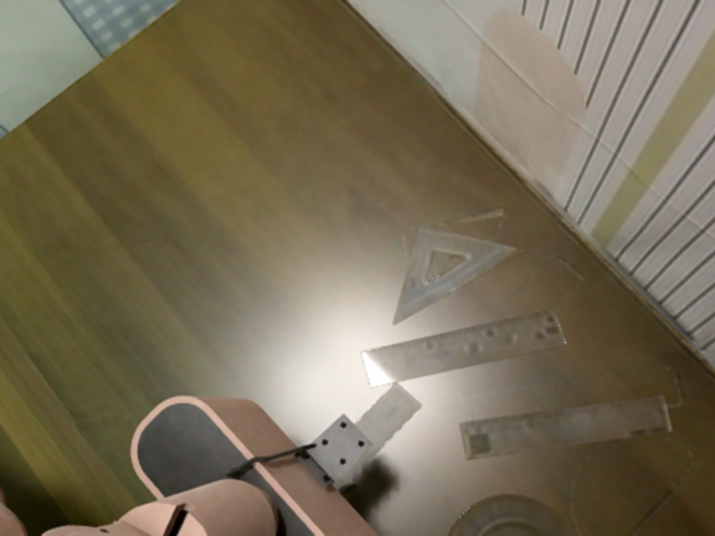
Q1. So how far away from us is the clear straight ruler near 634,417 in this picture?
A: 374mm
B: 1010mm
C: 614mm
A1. C

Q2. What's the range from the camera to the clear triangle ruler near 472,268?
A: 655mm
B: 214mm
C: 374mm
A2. A

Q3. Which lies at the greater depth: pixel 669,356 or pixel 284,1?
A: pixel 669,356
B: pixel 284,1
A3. B

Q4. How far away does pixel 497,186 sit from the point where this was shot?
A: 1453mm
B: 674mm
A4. B

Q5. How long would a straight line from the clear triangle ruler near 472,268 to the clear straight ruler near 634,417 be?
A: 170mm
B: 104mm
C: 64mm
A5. A

